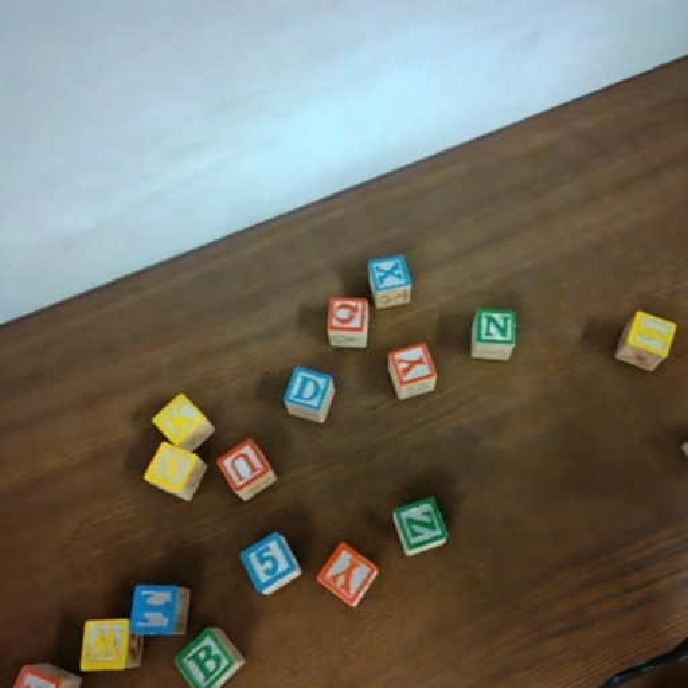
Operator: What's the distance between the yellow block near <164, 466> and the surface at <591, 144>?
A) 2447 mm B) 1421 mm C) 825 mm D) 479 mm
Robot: D) 479 mm
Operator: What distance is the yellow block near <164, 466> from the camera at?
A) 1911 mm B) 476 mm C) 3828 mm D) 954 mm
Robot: B) 476 mm
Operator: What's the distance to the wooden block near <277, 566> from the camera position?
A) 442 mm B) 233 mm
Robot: A) 442 mm
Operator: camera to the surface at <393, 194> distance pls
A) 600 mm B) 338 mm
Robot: A) 600 mm
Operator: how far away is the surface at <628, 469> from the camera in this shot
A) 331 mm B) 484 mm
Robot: B) 484 mm
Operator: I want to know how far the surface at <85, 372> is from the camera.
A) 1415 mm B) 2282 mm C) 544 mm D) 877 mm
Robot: C) 544 mm
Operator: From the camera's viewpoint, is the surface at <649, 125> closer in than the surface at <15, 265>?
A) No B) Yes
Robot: A) No
